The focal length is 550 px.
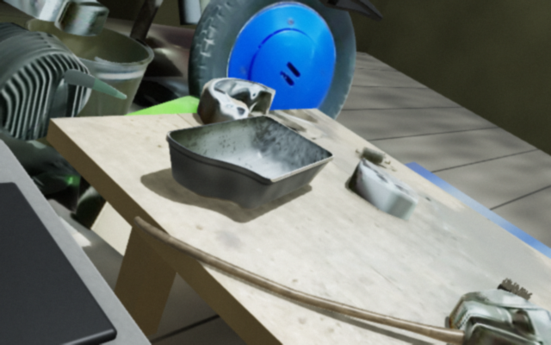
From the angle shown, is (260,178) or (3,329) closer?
(3,329)

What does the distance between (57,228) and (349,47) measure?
2.591 ft

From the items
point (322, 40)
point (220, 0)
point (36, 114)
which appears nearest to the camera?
point (36, 114)

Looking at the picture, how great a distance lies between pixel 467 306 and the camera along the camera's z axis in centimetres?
46.1

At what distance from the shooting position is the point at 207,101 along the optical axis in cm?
67.7

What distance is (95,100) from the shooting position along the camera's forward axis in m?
0.94

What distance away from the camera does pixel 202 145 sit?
0.56 m

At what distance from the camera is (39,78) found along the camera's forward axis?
71.5 cm

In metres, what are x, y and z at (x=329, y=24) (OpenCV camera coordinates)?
(0.107, -0.293, 1.089)

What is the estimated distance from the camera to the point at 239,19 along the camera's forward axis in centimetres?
102.0

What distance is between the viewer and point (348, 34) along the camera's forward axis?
1.11m

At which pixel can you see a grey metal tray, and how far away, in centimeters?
[263,151], 65.1 centimeters

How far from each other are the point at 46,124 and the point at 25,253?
42.2 centimetres

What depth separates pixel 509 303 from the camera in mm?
473

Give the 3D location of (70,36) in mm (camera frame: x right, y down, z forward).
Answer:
(-396, -261, 1060)

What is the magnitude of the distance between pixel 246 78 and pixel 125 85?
0.767 feet

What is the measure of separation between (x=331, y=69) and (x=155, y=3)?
0.43m

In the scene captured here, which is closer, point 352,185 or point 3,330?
point 3,330
